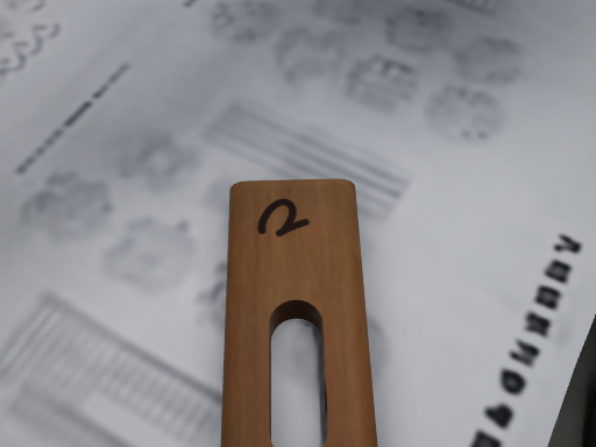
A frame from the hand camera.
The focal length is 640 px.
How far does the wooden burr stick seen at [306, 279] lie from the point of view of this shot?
13.0 centimetres.
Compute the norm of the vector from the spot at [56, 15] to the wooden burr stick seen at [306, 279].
11.6 centimetres.
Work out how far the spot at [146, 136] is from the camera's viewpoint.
16.3 centimetres.
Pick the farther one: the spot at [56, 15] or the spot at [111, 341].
The spot at [56, 15].
